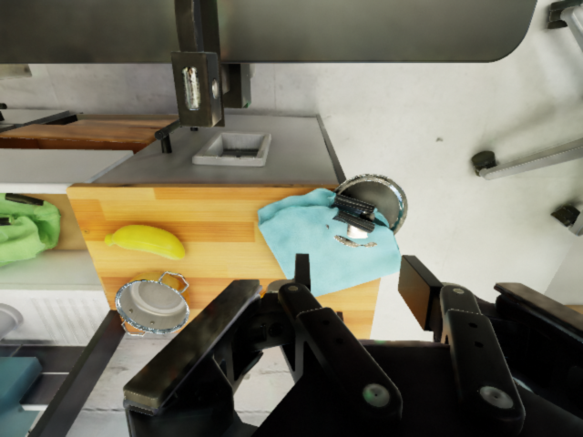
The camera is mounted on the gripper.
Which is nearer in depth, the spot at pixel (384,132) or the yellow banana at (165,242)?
The yellow banana at (165,242).
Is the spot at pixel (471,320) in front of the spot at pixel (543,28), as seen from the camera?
Yep.
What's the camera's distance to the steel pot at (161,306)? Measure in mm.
Approximately 453 millimeters.
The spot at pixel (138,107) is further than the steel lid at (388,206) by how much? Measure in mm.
Approximately 502 millimeters.
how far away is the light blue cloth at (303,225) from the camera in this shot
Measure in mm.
Approximately 376 millimeters.
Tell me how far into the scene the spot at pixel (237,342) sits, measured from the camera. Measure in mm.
Approximately 113 millimeters.
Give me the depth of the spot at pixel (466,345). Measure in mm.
Approximately 82 millimeters.
